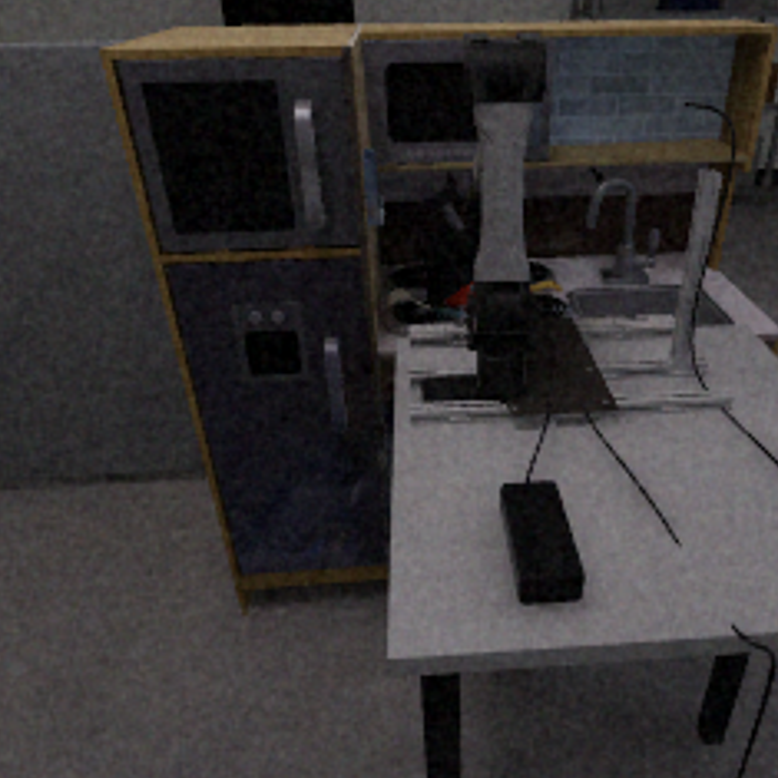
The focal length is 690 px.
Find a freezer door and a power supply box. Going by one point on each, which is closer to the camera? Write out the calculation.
Freezer door: at (240, 157), depth: about 95.6 cm
Power supply box: at (561, 567), depth: about 59.2 cm
Depths: 59.2 < 95.6
Answer: power supply box
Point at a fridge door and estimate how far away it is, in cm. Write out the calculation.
Pixel: (269, 316)
Edges: (205, 422), (374, 406)
Size in pixels = sqrt((374 - 205)^2 + (422 - 406)^2) = 170 px
True size: about 28.5 cm
Distance from the camera = focal length * true size / size in pixels = 690 * 28.5 / 170 = 115.7 cm
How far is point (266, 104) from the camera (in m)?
0.924
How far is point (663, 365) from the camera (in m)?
0.918
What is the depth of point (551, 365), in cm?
91.2
